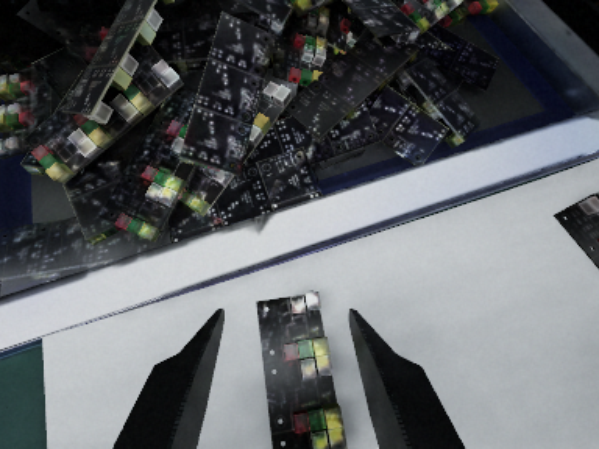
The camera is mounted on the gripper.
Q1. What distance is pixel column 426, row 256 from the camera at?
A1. 19.1 centimeters

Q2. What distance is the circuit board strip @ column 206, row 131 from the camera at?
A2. 17.3 centimeters

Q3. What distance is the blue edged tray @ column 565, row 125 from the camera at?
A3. 22.0 centimeters

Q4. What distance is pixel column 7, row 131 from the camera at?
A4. 21.0 centimeters

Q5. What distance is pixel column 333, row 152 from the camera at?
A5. 20.3 centimeters

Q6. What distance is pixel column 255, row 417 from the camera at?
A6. 15.3 centimeters

